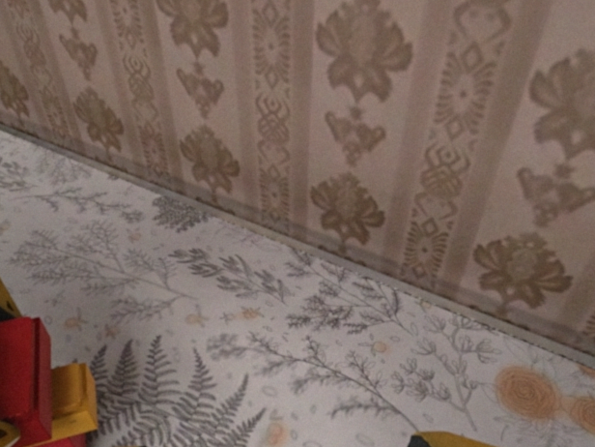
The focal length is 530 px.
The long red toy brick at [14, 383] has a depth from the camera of 25 cm.
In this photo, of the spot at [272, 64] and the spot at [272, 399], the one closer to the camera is the spot at [272, 399].
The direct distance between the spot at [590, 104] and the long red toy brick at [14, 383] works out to 34 cm.
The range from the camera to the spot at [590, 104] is 31 cm.
